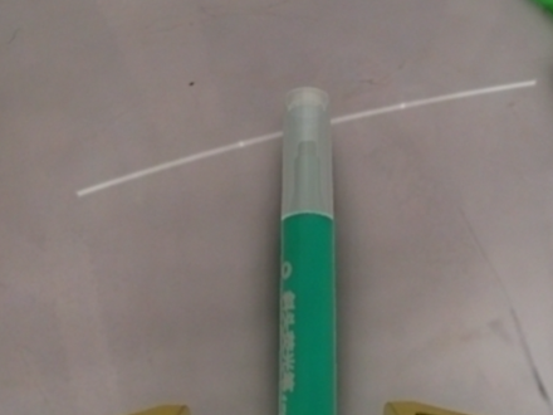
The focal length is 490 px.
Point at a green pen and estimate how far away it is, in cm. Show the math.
Location: (309, 255)
Endpoints: (280, 391), (335, 391)
Size in the image = 335 − 280 = 55 px
Actual size ≈ 1.5 cm
Depth = focal length × actual size / size in the image = 490 × 1.5 / 55 = 13.4 cm
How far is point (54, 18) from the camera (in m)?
0.17
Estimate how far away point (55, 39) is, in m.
0.17
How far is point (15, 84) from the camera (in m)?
0.16
